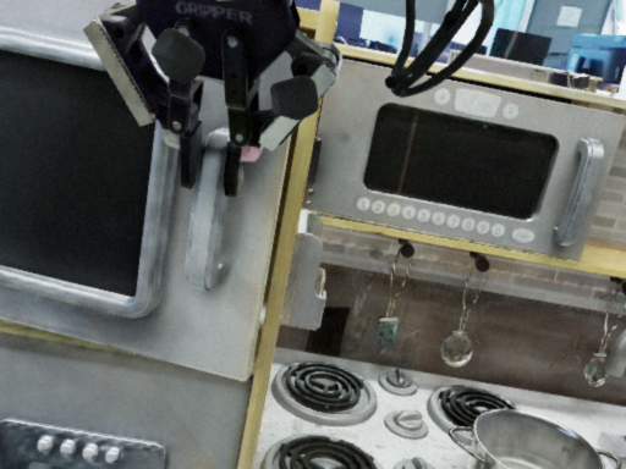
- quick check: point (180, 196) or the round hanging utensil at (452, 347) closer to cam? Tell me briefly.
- Closer: point (180, 196)
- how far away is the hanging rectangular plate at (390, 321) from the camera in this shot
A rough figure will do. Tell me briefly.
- Looks like 84 centimeters.
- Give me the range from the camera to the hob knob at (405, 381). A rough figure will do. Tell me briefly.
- Looks like 87 centimeters.
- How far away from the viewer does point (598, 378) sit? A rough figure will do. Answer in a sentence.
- I'd estimate 86 centimeters.
